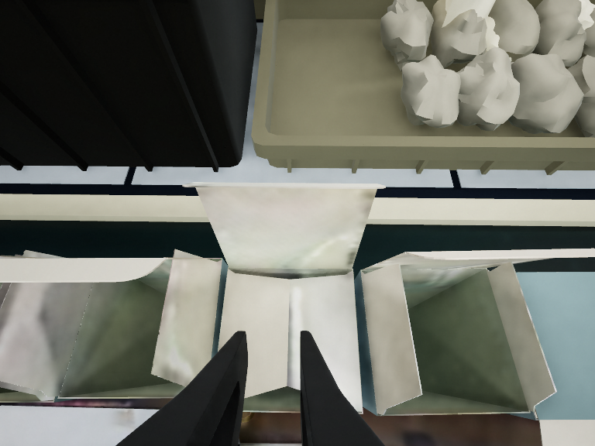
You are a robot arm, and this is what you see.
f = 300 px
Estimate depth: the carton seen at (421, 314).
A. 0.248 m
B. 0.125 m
A. 0.248 m

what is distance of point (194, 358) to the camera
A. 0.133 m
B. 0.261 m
A. 0.133 m

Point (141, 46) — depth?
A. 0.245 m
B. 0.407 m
A. 0.245 m

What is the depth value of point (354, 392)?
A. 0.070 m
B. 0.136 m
B. 0.136 m

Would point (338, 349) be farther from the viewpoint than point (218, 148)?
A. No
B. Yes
A. No

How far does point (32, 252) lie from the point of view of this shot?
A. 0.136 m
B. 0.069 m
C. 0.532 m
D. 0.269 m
A. 0.136 m

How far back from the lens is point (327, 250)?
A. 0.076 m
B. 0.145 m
B. 0.145 m

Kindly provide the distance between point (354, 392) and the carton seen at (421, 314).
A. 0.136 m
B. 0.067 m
A. 0.136 m

